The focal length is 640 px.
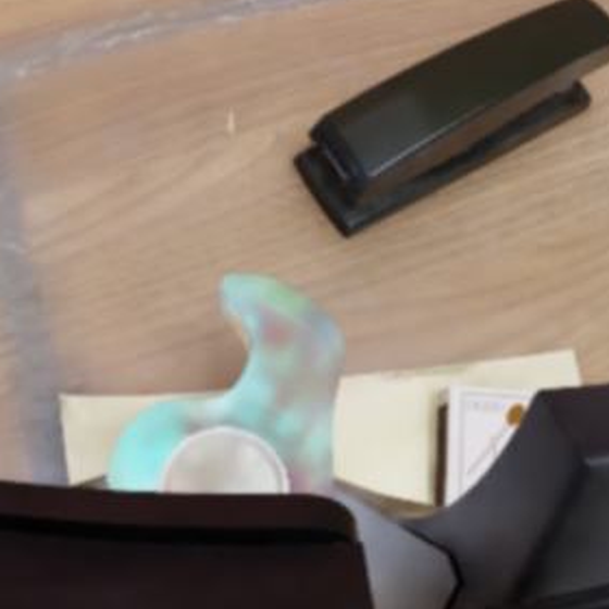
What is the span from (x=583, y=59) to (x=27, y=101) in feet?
0.770

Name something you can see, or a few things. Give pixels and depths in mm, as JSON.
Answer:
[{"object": "black stapler", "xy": [520, 64], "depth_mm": 224}]

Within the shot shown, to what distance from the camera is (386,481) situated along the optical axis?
0.216m

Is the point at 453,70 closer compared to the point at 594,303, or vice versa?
the point at 453,70

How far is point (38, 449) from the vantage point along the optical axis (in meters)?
0.200

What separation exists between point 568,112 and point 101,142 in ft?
0.695

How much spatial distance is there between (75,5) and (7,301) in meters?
0.149

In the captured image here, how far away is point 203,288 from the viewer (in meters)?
0.230

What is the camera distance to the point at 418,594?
8.5cm

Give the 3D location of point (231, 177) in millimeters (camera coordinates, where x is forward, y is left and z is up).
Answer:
(247, 28, 50)

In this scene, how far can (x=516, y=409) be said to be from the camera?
0.218 metres

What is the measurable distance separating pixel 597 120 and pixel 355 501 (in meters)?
0.254

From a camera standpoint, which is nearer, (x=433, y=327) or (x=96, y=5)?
(x=433, y=327)

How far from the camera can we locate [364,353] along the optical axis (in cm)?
23.2

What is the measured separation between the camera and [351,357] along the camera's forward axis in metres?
0.230

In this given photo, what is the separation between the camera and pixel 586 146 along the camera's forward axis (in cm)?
28.4

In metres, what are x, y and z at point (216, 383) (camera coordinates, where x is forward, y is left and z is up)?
(0.219, 0.030, -0.028)
